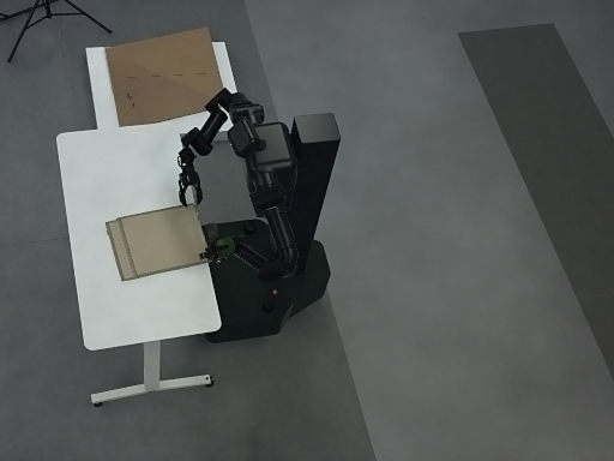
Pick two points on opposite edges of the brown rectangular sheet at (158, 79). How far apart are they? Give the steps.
Actual span ≈ 67.0 cm
Endpoints: (112, 89), (218, 67)
Span in pixels = √((218 - 112)² + (89 - 67)²) = 108 px
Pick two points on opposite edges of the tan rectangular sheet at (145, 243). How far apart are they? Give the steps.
Actual span ≈ 42.3 cm
Endpoints: (112, 251), (202, 231)
Span in pixels = √((202 - 112)² + (251 - 231)²) = 92 px
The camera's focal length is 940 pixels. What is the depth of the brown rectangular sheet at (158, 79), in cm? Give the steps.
Depth = focal length · actual span / span in pixels = 940 · 67.0 / 108 = 583.1 cm
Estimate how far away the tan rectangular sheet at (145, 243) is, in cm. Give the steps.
Depth = focal length · actual span / span in pixels = 940 · 42.3 / 92 = 432.2 cm
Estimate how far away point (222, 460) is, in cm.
466.2
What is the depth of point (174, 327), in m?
4.147
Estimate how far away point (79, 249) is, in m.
4.294
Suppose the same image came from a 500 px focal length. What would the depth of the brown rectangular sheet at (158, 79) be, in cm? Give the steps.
Depth = focal length · actual span / span in pixels = 500 · 67.0 / 108 = 310.2 cm
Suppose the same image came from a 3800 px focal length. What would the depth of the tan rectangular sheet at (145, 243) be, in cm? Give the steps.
Depth = focal length · actual span / span in pixels = 3800 · 42.3 / 92 = 1747.2 cm
